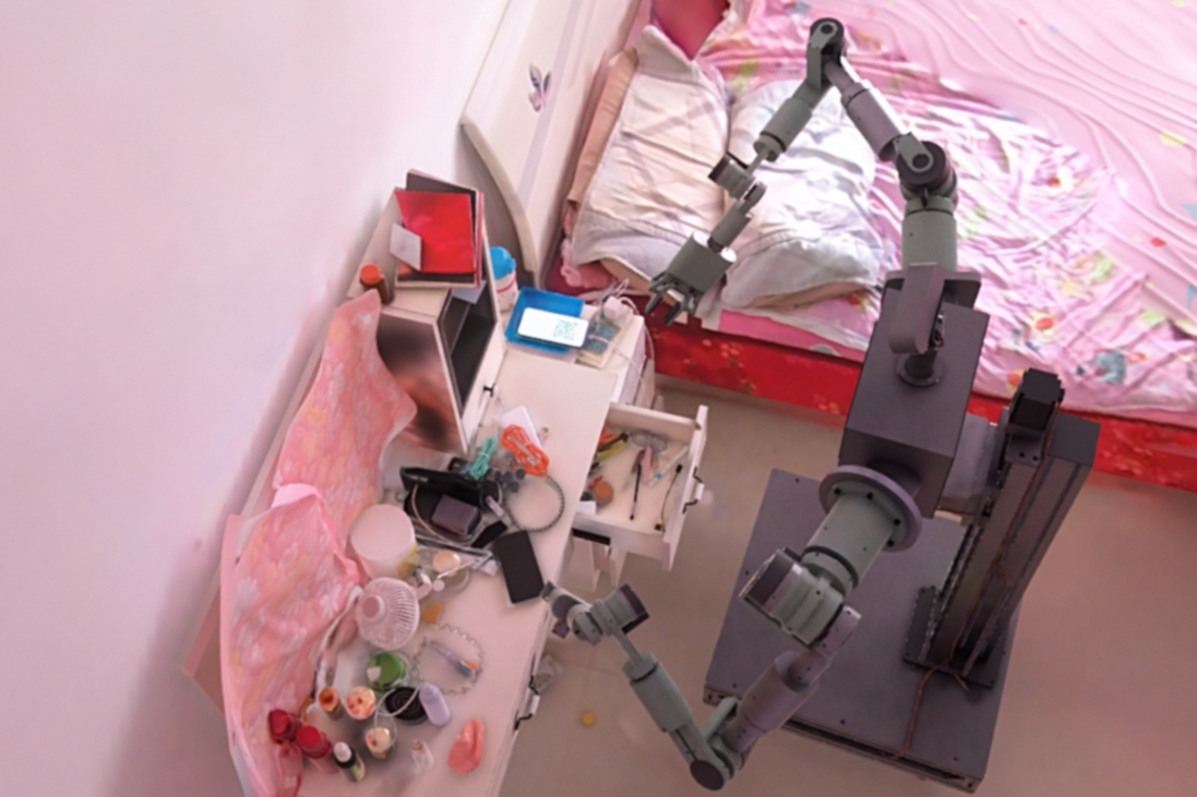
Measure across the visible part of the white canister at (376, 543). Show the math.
Physical size ≈ 13.1 cm
Edges: (351, 543), (417, 543)
Size in the image = 417 − 351 = 66 px
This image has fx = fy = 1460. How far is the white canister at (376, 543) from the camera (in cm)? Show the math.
Distance from the camera = focal length × physical size ÷ size in the image = 1460 × 13.1 ÷ 66 = 289.8 cm
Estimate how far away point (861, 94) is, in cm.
268.7
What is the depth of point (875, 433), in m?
2.23
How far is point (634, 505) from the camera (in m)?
3.02
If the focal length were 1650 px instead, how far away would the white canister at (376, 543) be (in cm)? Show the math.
Distance from the camera = focal length × physical size ÷ size in the image = 1650 × 13.1 ÷ 66 = 327.5 cm
